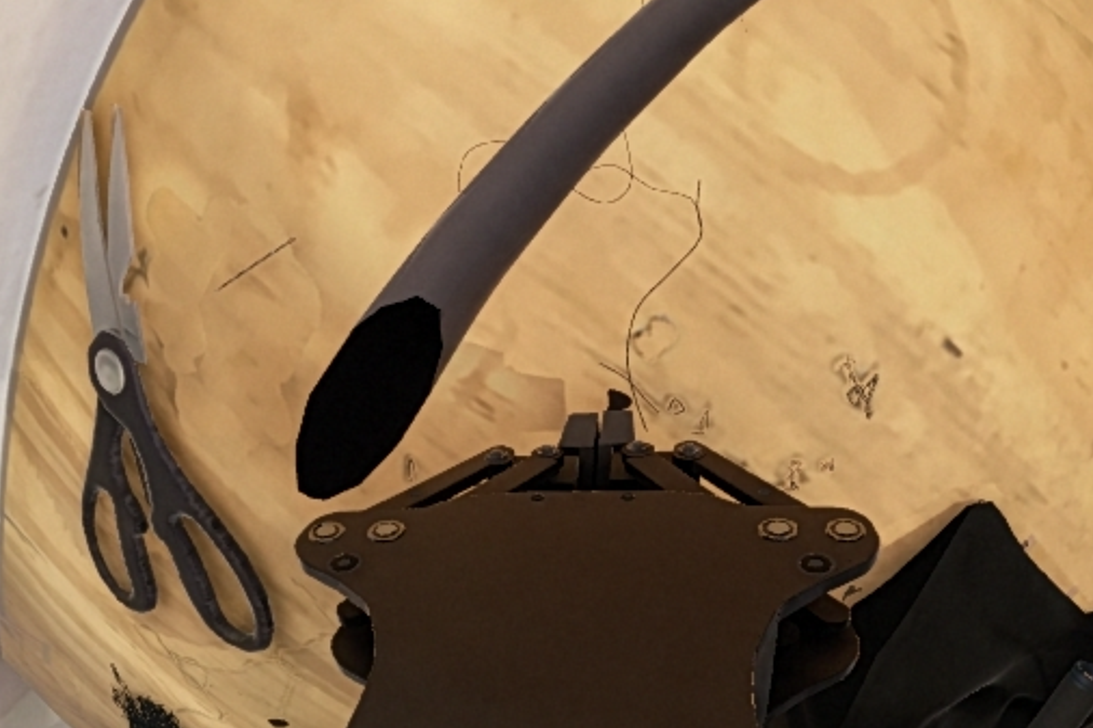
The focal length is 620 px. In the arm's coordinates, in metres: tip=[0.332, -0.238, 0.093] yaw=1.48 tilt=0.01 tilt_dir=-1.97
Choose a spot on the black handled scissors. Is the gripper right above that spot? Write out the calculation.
Black handled scissors: pixel (124, 318)
Where the gripper would land: (605, 416)
Gap right in the picture ≈ -0.168 m
Gap up in the picture ≈ 0.024 m
Picture right, in the arm's axes = (cos(yaw), sin(yaw)) = (cos(1.48), sin(1.48)) = (0.091, 0.996)
Picture up, in the arm's axes = (-sin(yaw), cos(yaw)) = (-0.996, 0.091)
Move = gap right · picture right + gap up · picture up = -0.168 · (0.091, 0.996) + 0.024 · (-0.996, 0.091) = (-0.039, -0.165) m
Target = tip + move = (0.332, -0.238) + (-0.039, -0.165) = (0.293, -0.403) m
Distance to move = √((-0.039)² + (-0.165)²) = 0.170 m
Lined up (within 0.02 m)? 0.170 ≥ 0.02, so no
